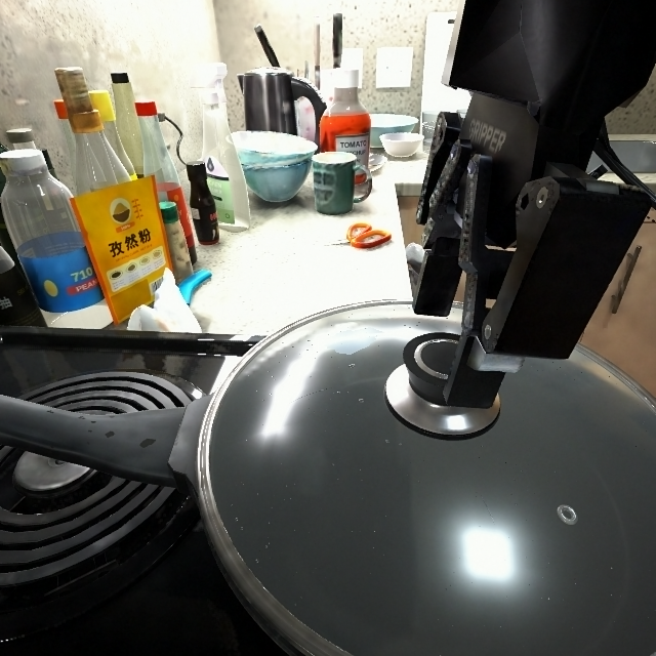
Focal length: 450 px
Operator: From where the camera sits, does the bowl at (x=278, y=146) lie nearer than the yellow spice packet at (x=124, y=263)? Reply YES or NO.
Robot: NO
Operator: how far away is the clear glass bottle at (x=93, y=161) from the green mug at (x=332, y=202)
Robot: 47.0 centimeters
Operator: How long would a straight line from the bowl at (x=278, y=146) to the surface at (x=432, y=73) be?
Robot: 74.1 centimeters
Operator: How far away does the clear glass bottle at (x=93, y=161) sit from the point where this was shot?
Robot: 54.6 centimeters
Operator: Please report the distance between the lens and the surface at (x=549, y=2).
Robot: 12.6 centimeters
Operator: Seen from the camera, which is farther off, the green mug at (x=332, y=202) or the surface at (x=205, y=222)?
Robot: the green mug at (x=332, y=202)
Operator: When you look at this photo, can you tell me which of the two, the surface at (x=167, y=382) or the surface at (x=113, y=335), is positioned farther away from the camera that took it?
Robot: the surface at (x=113, y=335)
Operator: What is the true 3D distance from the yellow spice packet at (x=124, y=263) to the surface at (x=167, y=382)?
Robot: 25.7 centimeters
